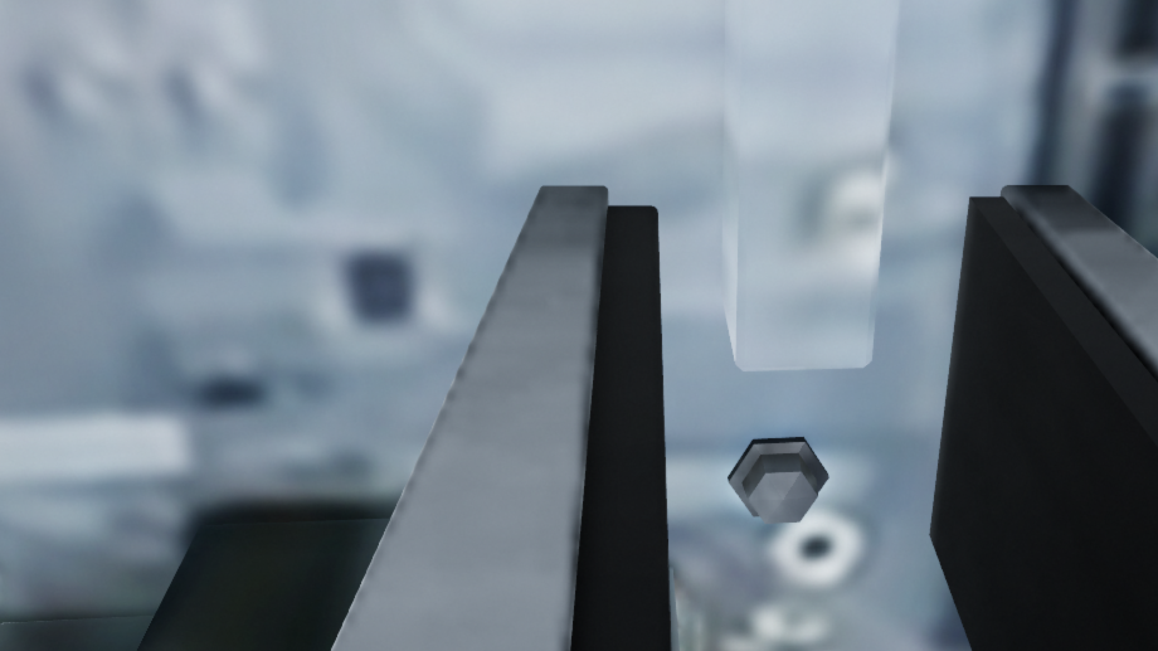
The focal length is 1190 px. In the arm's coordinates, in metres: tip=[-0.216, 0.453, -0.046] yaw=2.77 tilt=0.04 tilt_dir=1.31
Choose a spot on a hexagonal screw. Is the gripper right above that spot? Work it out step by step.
Hexagonal screw: at (769, 480)
Going straight down, the gripper lands at: (781, 306)
Offset right in the picture ≈ 0.000 m
Offset up in the picture ≈ -0.013 m
Picture right, in the arm's axes = (cos(yaw), sin(yaw)) = (cos(2.77), sin(2.77)) = (-0.932, 0.363)
Picture up, in the arm's axes = (-sin(yaw), cos(yaw)) = (-0.363, -0.932)
Move = offset right * picture right + offset up * picture up = 0.000 * (-0.932, 0.363) + (-0.013) * (-0.363, -0.932) = (0.005, 0.012) m
New position = tip + move = (-0.216, 0.453) + (0.005, 0.012) = (-0.211, 0.465) m
Length of the move = sqrt(0.005^2 + 0.012^2) = 0.013 m
Lined up (within 0.02 m)? 0.013 < 0.02, so yes
